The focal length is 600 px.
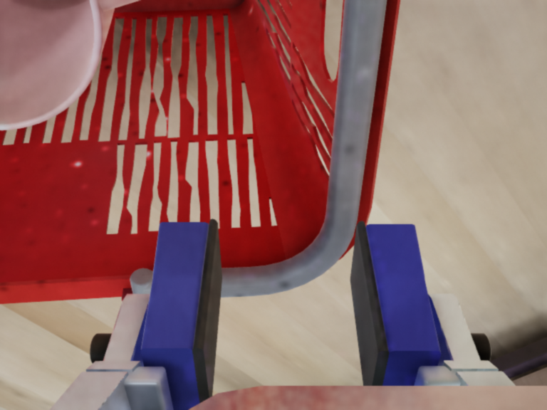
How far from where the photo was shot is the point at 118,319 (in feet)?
0.354

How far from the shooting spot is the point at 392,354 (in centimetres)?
10.0

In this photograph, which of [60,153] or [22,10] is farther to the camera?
[22,10]

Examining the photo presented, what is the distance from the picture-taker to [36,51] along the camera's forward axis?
0.235 meters

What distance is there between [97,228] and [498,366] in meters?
0.343

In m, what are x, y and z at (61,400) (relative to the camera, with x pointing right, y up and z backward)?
(-0.033, -0.031, -0.095)

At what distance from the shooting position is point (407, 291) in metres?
0.110

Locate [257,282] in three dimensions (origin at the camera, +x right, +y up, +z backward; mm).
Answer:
(-5, -24, -185)

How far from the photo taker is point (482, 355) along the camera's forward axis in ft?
0.360

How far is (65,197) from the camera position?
0.212 metres

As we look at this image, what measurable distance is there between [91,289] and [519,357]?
347mm

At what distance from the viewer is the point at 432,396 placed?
58 mm

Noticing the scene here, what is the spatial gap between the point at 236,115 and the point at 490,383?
0.161 m

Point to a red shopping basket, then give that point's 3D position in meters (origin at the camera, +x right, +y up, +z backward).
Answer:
(312, 235), at (0.013, -0.010, -0.198)

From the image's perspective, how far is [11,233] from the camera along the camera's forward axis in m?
0.202

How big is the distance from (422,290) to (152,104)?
16.1 cm

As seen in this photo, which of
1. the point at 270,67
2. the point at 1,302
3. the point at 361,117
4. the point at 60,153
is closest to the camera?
the point at 361,117

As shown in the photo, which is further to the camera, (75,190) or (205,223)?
(75,190)
